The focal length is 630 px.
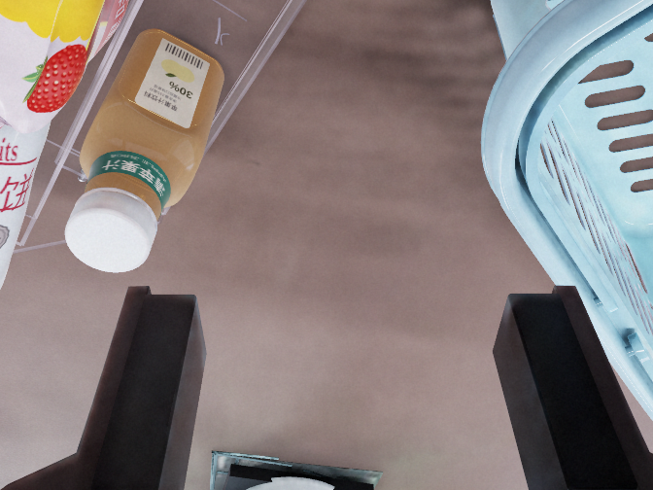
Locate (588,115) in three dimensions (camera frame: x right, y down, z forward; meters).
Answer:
(0.178, -0.088, 0.434)

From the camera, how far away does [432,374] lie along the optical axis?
0.62 m

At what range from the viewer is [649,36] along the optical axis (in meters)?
0.40

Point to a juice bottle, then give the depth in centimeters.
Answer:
(132,147), 31.2 centimeters

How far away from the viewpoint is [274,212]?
1.609 ft

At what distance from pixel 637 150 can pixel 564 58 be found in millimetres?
275

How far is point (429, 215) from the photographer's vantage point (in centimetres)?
49.3

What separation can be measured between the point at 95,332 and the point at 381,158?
315mm

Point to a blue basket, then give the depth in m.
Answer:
[623, 4], 0.205 m

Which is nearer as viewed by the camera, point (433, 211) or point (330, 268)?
point (433, 211)

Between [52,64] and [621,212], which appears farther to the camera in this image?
[621,212]

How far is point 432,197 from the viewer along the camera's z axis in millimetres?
482

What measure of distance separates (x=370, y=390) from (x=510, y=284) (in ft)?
0.61

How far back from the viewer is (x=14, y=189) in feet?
0.89

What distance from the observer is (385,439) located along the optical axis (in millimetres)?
697

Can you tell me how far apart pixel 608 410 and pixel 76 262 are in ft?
1.59

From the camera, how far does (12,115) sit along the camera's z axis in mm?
227

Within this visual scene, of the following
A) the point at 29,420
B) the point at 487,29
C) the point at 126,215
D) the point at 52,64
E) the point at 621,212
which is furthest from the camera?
the point at 29,420

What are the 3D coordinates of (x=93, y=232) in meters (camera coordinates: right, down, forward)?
(-0.105, -0.005, 0.284)
